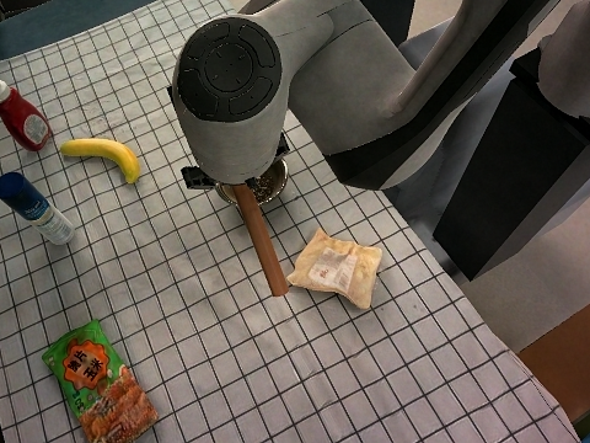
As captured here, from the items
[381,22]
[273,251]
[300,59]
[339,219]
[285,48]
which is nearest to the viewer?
[285,48]

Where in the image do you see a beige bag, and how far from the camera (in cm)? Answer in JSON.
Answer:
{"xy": [322, 256], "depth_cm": 76.5}

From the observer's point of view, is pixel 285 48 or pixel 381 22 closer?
pixel 285 48

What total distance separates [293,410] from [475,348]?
11.25 inches

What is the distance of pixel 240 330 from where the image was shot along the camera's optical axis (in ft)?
2.44

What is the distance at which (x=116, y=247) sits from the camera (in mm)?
818

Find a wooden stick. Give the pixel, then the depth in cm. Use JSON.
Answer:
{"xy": [246, 195], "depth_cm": 63.5}

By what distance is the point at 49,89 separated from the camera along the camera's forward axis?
100.1 cm

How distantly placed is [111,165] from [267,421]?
0.56m

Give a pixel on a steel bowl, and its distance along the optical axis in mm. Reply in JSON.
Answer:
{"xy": [282, 170], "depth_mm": 837}

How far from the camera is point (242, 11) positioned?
1.189ft

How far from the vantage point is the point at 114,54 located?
1040 mm

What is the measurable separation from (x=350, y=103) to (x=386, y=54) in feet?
0.15

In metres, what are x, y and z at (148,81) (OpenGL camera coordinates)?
(-0.318, 0.302, -0.998)

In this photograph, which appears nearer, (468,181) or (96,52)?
(468,181)

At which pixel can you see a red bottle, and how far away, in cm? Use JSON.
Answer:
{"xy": [32, 131], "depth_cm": 88.4}

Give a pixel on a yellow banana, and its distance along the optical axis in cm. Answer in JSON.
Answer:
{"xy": [125, 163], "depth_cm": 86.6}

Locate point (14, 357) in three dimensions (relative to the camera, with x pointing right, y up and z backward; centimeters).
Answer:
(-45.6, -22.1, -73.7)

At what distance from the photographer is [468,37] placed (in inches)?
10.41

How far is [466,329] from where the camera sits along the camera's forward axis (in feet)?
2.40

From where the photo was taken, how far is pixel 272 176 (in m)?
0.86

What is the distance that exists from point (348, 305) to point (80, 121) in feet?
2.19
